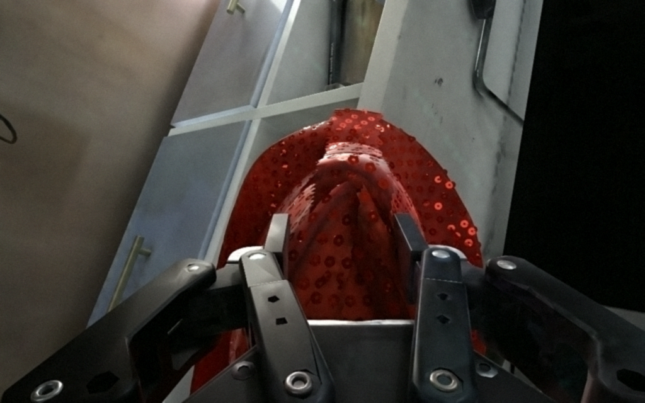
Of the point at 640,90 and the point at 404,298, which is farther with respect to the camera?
the point at 640,90

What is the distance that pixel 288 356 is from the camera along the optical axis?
7.4 centimetres

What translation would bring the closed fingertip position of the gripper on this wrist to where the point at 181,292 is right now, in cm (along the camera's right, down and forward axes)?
(-4.6, 1.1, -6.5)

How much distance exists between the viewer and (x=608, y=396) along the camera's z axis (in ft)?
0.239

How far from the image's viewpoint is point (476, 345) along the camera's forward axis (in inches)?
9.01

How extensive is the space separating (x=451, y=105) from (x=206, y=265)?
41.5 cm

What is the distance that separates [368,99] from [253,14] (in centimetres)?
37.3

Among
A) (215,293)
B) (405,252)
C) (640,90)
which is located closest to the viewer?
(215,293)

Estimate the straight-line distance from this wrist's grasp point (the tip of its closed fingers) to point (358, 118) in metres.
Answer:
0.116

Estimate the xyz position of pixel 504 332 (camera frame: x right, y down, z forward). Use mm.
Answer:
(55, 40, 117)

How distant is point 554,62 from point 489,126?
12.6 centimetres

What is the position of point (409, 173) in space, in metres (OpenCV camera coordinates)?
(0.057, -0.019, 0.256)

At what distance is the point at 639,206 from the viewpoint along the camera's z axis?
16.65 inches

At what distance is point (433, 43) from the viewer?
1.408 feet

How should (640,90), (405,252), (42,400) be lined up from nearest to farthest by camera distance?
(42,400) → (405,252) → (640,90)

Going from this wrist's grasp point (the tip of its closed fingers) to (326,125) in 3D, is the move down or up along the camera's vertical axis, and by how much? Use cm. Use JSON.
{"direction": "up", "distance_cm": 6.4}

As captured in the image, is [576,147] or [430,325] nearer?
[430,325]

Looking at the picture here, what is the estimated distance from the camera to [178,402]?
440 millimetres

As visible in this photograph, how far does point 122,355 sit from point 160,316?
0.017 m

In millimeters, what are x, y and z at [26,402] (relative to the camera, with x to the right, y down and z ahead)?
(-54, 36, 70)

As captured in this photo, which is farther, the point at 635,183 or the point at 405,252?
the point at 635,183

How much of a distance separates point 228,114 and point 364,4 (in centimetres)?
27.6

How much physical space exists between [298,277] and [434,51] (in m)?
0.369

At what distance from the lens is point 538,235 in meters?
0.476

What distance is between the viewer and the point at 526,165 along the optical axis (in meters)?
0.515

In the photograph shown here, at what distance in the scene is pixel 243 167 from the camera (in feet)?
1.628

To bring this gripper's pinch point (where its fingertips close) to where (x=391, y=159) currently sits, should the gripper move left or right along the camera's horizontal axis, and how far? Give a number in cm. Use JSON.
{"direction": "right", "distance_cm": 3.7}
